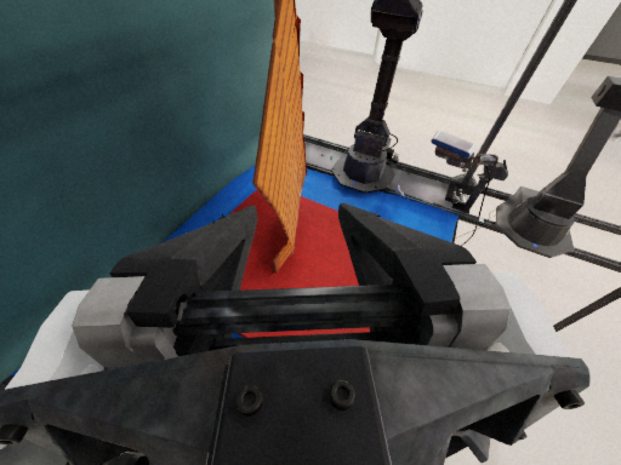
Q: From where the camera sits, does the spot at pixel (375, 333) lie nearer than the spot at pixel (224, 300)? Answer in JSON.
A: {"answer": false}
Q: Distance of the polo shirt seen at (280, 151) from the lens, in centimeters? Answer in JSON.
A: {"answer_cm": 35.2}
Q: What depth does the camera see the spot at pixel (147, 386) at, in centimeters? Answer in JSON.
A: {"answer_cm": 5.8}
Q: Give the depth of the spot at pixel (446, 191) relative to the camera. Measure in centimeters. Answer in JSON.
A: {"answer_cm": 91.0}
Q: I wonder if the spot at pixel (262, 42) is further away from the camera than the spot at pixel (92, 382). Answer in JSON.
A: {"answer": true}
